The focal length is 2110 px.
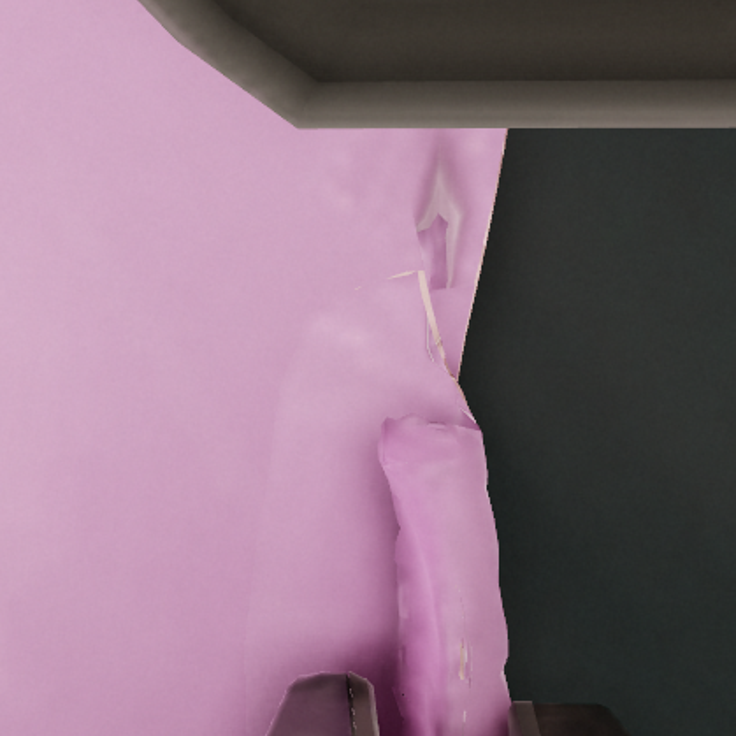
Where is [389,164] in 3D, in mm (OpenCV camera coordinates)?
(1, -11, 116)

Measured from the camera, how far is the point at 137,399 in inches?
4.48

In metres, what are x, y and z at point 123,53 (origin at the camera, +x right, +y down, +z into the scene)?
(-0.013, -0.017, 0.113)

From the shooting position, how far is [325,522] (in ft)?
0.380

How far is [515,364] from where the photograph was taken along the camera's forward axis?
15.5 centimetres

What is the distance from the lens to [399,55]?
2.4 centimetres

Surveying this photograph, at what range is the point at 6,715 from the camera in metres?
0.113

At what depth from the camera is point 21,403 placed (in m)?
0.113

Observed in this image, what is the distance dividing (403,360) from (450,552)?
0.013 meters

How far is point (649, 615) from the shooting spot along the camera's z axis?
16.2cm

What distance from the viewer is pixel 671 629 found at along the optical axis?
6.41 inches

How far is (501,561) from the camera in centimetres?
15.6

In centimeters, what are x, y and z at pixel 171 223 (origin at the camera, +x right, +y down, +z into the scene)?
(-1.1, -0.8, 11.4)
